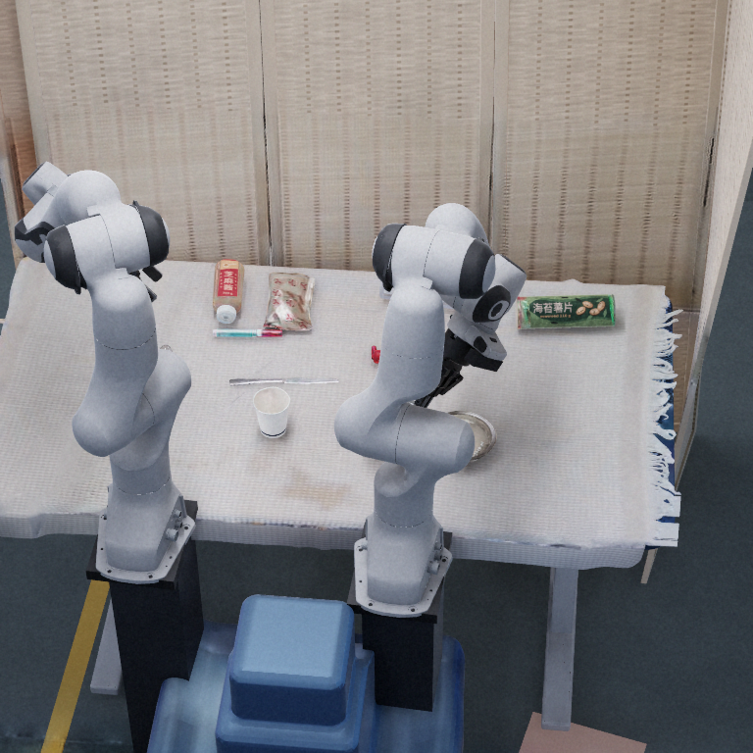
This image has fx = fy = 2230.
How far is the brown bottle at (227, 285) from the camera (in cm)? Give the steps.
True size ~ 6.2 cm
Opposite edges: (213, 284), (243, 287)
Size in the image = sqrt((243 - 213)**2 + (287 - 284)**2) = 30 px
Distance from the camera = focal length * true size / size in the image = 2230 * 6.2 / 30 = 460.9 cm
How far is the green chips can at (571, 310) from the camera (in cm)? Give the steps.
True size ~ 19.6 cm
Opposite edges: (521, 312), (615, 310)
Size in the image = sqrt((615 - 521)**2 + (312 - 310)**2) = 94 px
Distance from the camera = focal length * true size / size in the image = 2230 * 19.6 / 94 = 465.0 cm
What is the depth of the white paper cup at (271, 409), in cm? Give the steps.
True size ~ 10.2 cm
Opposite edges: (271, 387), (271, 438)
Size in the image = 438 - 387 = 51 px
Distance from the camera = focal length * true size / size in the image = 2230 * 10.2 / 51 = 446.0 cm
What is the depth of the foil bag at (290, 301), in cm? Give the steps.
True size ~ 9.1 cm
Opposite edges: (267, 300), (310, 302)
Size in the image = sqrt((310 - 267)**2 + (302 - 300)**2) = 43 px
Distance from the camera = focal length * true size / size in the image = 2230 * 9.1 / 43 = 471.9 cm
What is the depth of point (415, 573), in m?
4.12
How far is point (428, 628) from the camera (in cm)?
428.6
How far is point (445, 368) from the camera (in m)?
4.39
